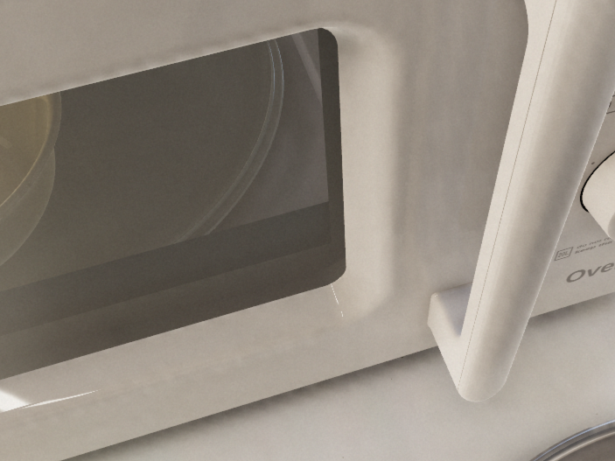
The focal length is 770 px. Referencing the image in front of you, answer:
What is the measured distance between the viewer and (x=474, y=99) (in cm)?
20.2

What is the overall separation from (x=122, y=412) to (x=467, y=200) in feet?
0.492

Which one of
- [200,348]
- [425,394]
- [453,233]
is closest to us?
[453,233]

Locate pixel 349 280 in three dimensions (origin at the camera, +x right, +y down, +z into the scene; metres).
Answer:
(0.015, 0.018, 0.280)

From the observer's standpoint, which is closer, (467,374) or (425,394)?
(467,374)

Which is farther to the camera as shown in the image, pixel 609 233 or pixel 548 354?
pixel 548 354

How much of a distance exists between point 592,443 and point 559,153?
0.563 feet

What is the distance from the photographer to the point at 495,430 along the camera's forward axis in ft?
1.062

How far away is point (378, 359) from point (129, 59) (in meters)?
0.194

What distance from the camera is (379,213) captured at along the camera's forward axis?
9.27 inches

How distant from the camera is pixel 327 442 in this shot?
1.068ft

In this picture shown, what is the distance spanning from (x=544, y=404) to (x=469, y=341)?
0.096m

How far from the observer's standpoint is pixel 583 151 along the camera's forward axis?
17.4 centimetres

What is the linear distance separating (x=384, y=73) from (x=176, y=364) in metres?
0.141

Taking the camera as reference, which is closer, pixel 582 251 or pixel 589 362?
pixel 582 251

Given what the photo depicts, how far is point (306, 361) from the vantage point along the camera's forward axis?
30.0 centimetres

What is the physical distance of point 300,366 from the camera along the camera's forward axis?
301 mm

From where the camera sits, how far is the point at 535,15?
0.148 meters

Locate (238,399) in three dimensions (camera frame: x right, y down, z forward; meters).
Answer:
(-0.028, 0.068, 0.309)

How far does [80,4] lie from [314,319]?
16.2 centimetres

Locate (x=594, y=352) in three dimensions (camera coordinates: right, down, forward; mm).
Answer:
(127, 54, 341)

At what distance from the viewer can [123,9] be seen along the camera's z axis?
150 mm

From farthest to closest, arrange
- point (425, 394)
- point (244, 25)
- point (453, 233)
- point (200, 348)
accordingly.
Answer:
1. point (425, 394)
2. point (200, 348)
3. point (453, 233)
4. point (244, 25)
